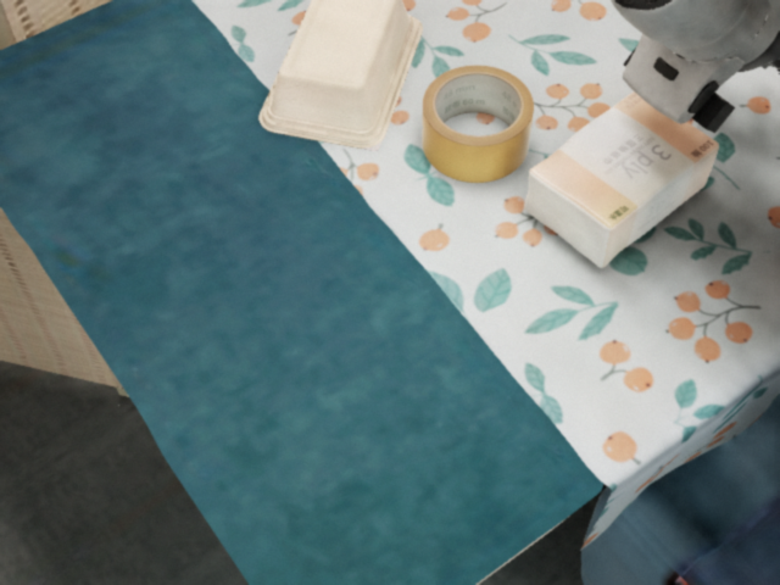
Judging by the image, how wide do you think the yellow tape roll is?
95 mm
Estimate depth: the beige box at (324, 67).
973 mm
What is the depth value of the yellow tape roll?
989 mm
